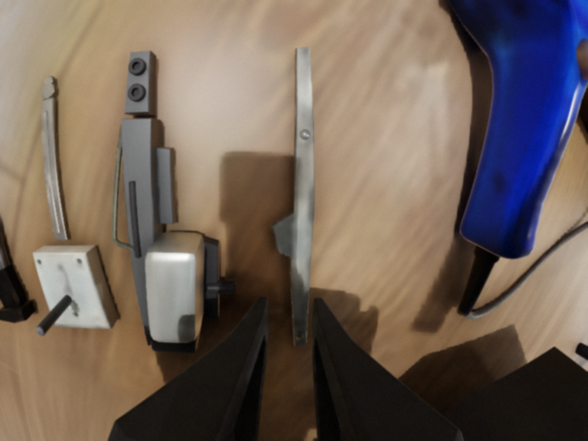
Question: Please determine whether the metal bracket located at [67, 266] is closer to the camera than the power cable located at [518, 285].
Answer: Yes

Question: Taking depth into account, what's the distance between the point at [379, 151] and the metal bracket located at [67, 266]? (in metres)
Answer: Around 0.129 m

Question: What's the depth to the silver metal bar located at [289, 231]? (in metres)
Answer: Around 0.107 m

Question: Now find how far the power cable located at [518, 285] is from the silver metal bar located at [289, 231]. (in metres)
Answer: Around 0.157 m

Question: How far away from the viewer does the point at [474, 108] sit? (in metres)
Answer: Around 0.111 m

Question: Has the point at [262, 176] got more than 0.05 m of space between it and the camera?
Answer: Yes

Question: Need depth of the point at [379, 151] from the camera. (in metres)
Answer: Around 0.108 m

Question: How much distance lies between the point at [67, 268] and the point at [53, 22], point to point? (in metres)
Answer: Around 0.100 m

